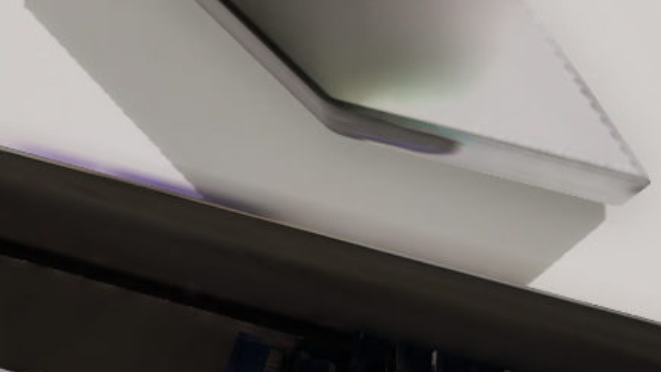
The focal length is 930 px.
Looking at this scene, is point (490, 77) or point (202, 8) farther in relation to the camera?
point (202, 8)

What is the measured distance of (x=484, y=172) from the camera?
19.9cm

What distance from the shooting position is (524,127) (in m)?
0.178

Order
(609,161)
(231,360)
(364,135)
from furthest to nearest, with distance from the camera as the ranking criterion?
(231,360)
(364,135)
(609,161)

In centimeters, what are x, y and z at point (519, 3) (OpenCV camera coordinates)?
(3.7, -3.6, 18.3)

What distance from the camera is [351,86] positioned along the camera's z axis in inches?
7.13

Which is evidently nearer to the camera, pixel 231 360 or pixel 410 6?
pixel 410 6

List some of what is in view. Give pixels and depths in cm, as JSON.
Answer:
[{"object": "blue filter", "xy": [245, 363], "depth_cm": 50.6}, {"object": "grey slab", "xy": [306, 8], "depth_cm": 18.5}]

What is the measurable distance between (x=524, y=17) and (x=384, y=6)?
0.027m

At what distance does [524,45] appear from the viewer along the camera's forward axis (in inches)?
7.13

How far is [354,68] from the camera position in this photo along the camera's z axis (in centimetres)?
18.2

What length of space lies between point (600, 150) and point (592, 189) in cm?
1.5

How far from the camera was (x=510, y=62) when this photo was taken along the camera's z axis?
0.592 ft

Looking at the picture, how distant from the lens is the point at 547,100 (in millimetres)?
178

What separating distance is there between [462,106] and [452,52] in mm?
11

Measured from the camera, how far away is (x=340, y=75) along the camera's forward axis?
0.596 ft

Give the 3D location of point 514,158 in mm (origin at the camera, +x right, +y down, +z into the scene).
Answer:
(36, -5, 183)
